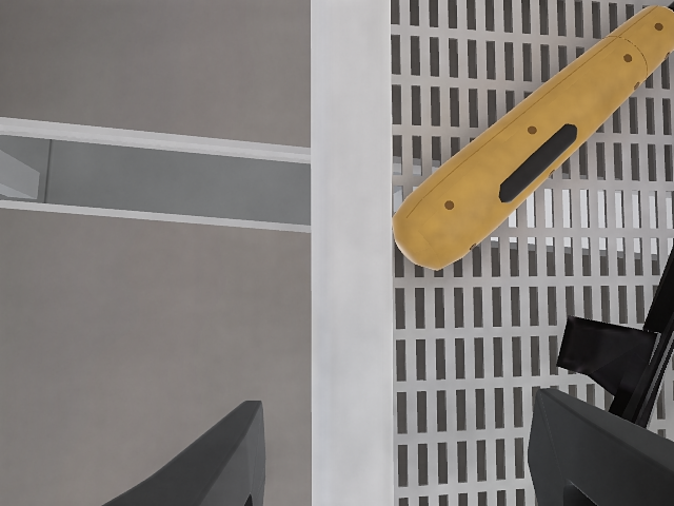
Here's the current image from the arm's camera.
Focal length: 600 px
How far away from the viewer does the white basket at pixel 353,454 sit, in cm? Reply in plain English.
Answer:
In this image, the depth of the white basket at pixel 353,454 is roughly 10.5 cm.
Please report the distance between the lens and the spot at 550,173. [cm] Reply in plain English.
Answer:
Relative to the camera, the spot at 550,173 sits at a depth of 21.1 cm.
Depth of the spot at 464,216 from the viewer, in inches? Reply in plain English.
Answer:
The distance between the lens and the spot at 464,216 is 7.7 in.
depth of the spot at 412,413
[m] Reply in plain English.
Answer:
From the lens, the spot at 412,413 is about 0.217 m away.
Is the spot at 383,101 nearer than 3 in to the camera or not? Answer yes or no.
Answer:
no
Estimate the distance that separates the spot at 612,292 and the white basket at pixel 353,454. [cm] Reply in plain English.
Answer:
Measured point to point, the spot at 612,292 and the white basket at pixel 353,454 are 16.7 cm apart.
